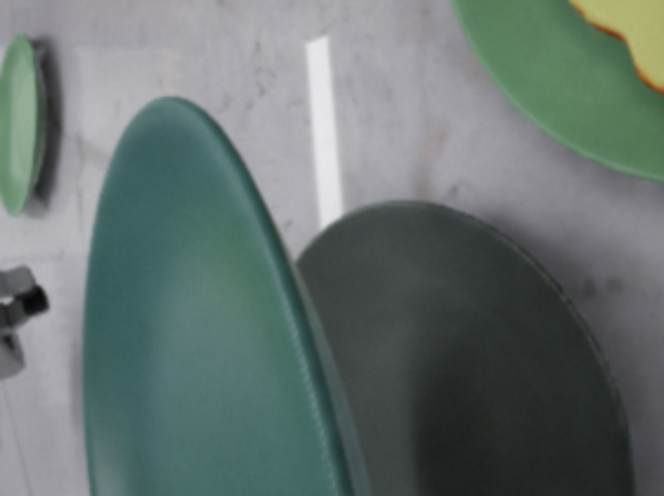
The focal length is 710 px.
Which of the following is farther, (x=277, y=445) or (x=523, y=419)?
(x=523, y=419)

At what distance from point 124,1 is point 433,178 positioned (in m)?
0.320

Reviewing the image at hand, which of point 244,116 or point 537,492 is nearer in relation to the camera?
point 537,492

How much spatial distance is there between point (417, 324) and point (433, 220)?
4.8 centimetres

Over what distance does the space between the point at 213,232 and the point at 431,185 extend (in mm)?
131

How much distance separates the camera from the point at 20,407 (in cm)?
77.2

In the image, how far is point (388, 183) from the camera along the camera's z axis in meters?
0.277

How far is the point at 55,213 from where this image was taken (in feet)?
1.976

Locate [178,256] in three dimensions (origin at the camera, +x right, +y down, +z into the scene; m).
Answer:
(-0.037, 0.002, 0.169)

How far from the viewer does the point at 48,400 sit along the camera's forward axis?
669 mm

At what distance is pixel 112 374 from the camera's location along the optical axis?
8.25 inches

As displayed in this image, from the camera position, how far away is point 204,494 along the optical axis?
16.4 cm

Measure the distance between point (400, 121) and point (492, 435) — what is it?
0.123 meters

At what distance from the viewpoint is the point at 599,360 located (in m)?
0.186

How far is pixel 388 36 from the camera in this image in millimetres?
271

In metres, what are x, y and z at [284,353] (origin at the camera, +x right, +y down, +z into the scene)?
(-0.008, 0.018, 0.120)

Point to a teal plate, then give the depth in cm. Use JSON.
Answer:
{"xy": [190, 431], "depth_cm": 17.1}

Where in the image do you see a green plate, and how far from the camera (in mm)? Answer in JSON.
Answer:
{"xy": [20, 81], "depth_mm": 668}

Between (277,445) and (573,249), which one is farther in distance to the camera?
(573,249)
